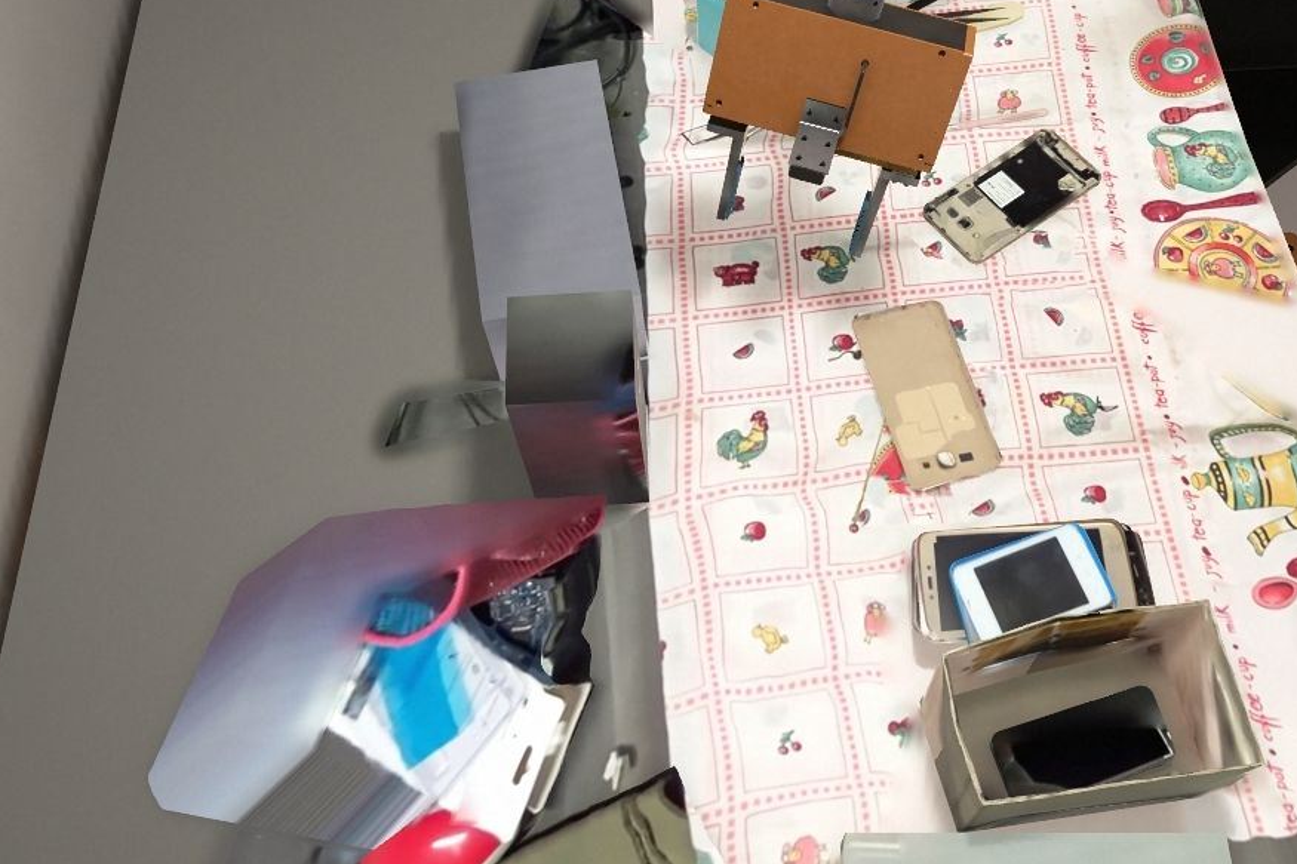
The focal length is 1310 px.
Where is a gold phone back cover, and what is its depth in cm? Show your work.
Position in the image: (944, 446)
Endpoints: (880, 407), (969, 375)
Span in the image = sqrt((969 - 880)**2 + (407 - 375)**2) = 95 px
Physical span ~ 7.7 cm
Distance from the camera = focal length * physical span / span in the image = 1310 * 7.7 / 95 = 106.2 cm
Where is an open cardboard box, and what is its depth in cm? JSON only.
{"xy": [1014, 686], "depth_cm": 91.3}
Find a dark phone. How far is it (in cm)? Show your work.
Position in the image: (1085, 743)
Endpoints: (1000, 774), (1163, 721)
Span in the image = sqrt((1163 - 1000)**2 + (774 - 721)**2) = 171 px
Physical span ~ 11.7 cm
Distance from the camera = focal length * physical span / span in the image = 1310 * 11.7 / 171 = 89.6 cm
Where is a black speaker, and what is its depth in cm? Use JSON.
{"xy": [549, 363], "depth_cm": 86.7}
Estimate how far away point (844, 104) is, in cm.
85.1
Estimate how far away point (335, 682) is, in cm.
90.3
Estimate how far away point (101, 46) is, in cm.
153.3
